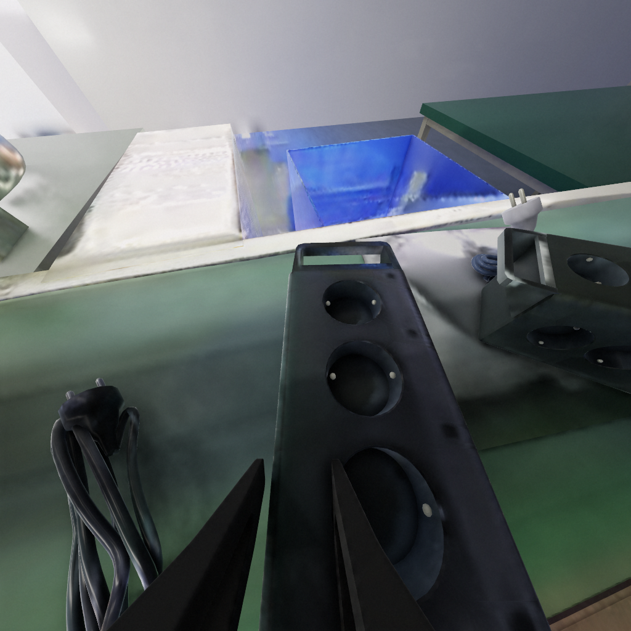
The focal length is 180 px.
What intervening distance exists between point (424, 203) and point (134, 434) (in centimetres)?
92.2

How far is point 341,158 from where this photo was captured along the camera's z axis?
2.165 feet

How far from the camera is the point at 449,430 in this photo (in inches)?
3.24

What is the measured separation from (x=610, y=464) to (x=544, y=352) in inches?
4.14

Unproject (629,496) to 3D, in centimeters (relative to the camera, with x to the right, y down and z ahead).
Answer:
(27.1, 15.7, 15.8)

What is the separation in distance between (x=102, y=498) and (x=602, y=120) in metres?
1.60

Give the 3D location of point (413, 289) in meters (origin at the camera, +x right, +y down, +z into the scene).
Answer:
(0.145, -0.039, 0.272)

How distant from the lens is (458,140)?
0.72 meters

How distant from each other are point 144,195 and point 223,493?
58.6 centimetres

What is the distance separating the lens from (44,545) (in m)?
0.15

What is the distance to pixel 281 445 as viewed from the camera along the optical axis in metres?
0.08

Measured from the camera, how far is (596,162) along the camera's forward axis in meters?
0.50

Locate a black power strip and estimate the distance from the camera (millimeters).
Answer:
(533, 283), 157 millimeters

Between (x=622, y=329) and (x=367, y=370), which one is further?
(x=622, y=329)

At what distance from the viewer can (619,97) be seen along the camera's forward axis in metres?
0.82

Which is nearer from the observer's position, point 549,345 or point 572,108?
point 549,345

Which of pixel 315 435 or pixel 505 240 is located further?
pixel 505 240

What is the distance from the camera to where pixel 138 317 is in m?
0.26
